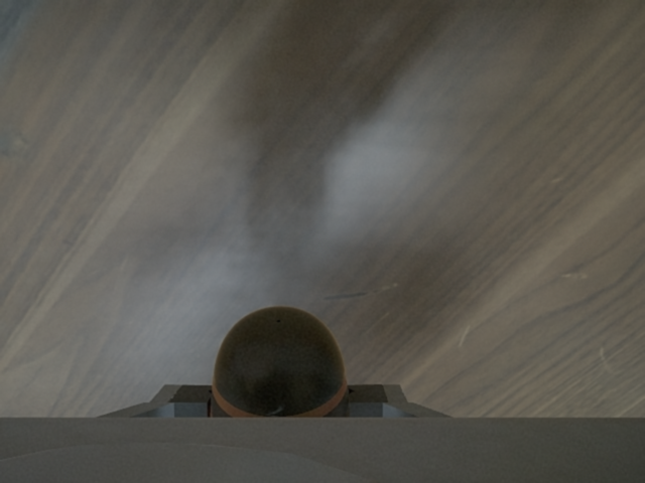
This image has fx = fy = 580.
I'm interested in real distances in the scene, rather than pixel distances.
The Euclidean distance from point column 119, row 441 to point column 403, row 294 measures 0.211 m.
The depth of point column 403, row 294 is 0.296 m.
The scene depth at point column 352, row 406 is 0.144 m.
